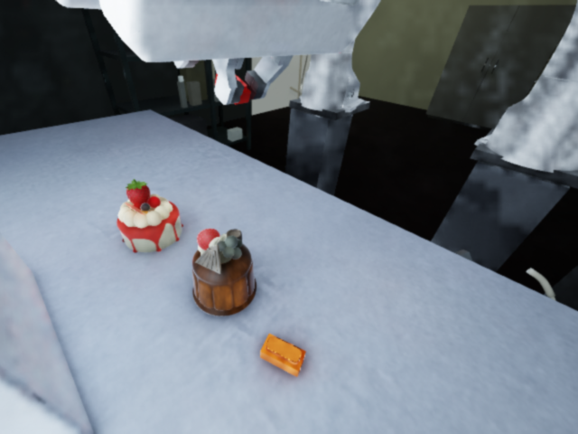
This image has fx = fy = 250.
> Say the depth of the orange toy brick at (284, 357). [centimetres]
18.5
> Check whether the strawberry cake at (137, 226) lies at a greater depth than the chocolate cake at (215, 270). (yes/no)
yes
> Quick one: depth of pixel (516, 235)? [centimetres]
56.6
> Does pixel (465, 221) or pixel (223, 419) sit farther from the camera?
pixel (465, 221)
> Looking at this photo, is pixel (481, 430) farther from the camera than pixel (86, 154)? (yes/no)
no
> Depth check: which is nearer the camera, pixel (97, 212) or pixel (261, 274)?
pixel (261, 274)
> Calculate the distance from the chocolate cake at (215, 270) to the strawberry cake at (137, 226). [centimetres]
11.8
